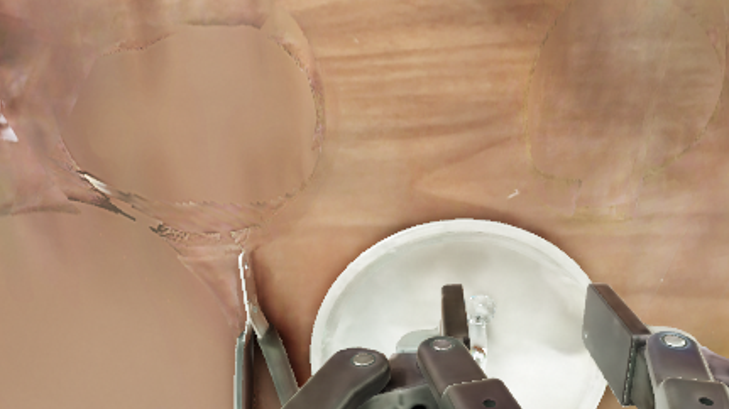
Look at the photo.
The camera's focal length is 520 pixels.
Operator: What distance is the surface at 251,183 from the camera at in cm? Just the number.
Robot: 31.4
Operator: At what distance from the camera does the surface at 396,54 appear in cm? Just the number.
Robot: 28.5
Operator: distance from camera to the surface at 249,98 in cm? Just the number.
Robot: 30.1
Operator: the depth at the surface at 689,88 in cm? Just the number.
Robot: 26.8
